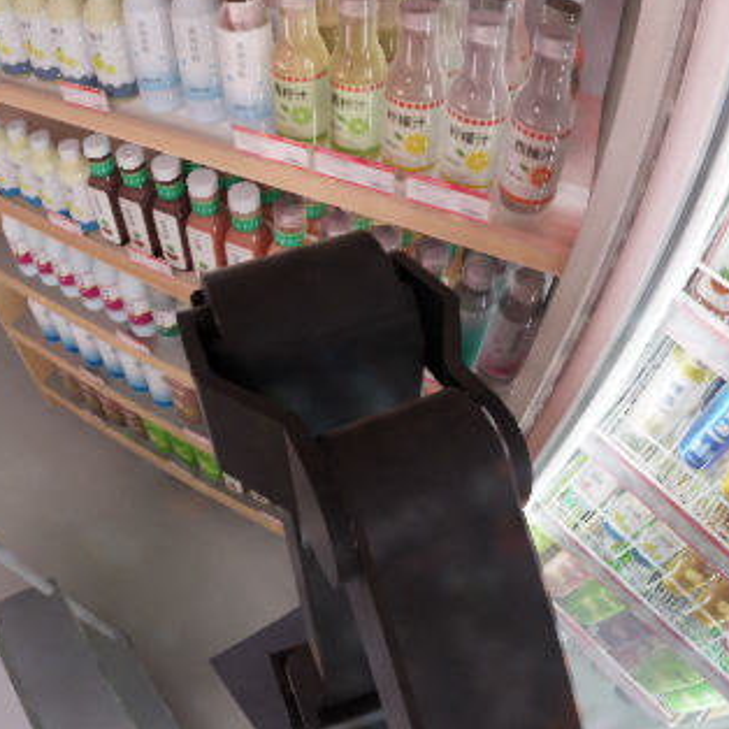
Please give distance of the lemon drink bottle at <481, 117> from pixel <82, 367>. (Unit: cm) Roughly is fine.
Answer:
137
Find the depth of the lemon drink bottle at <481, 117>. (Unit: cm) Roughly is fine.
Answer:
54
So how much further back is pixel <59, 361> than pixel <386, 330>, then? (Unit: cm) Roughly is fine.
Answer:
137
Can you measure pixel <145, 391> to pixel <59, 361>? (Unit: cm) Roughly is fine.
Answer:
29
What depth would a depth sensor at the camera report for pixel <456, 175>? (Unit: cm) Roughly is fine.
Answer:
61
How far does pixel <145, 391> lie from the point of view of this shot? (Unit: cm) Roughly is fine.
Answer:
153
Pixel <363, 38> to pixel <251, 63>, how far? (Unit: cm) Roughly is fine.
Answer:
13
